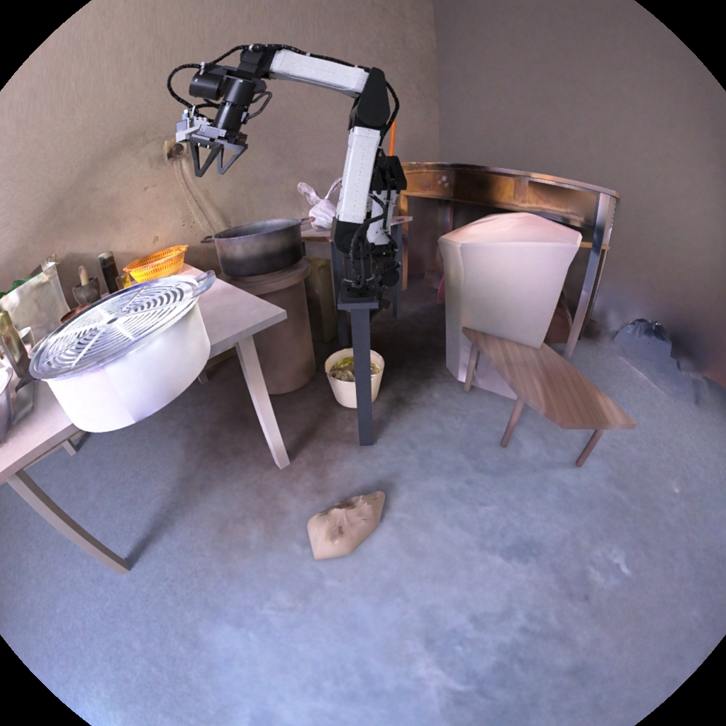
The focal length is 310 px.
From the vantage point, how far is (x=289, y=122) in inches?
44.12

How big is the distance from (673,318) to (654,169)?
2.880ft

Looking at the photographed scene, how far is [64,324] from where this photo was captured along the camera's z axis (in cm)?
39.7

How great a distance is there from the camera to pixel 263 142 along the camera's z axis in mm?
1090

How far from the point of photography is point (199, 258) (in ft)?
3.70

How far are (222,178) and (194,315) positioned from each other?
0.98 metres

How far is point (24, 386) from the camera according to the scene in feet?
1.33

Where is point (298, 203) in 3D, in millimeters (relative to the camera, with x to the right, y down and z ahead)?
(-317, -777, 1369)

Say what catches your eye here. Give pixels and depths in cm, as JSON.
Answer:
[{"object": "orange plastic basket", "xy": [156, 273], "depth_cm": 84.8}, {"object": "low stool", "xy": [555, 393], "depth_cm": 75.6}, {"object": "bag", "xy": [340, 538], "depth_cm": 66.2}, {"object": "round steamer rack", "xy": [103, 325], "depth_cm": 37.4}, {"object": "waste bin", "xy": [346, 398], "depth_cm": 108.1}, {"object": "dark metal pot", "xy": [271, 247], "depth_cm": 88.7}]

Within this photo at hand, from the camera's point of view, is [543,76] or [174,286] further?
[543,76]

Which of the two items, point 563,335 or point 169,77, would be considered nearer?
point 169,77

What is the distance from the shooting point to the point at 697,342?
3.587 feet

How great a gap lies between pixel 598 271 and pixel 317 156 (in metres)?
1.53

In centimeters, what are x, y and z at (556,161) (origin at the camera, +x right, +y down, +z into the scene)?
(117.5, -122.6, 136.5)

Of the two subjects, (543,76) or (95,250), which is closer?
(95,250)

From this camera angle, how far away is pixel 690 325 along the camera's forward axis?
110.8cm

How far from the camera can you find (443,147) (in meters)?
1.87

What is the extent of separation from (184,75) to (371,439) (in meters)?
1.54
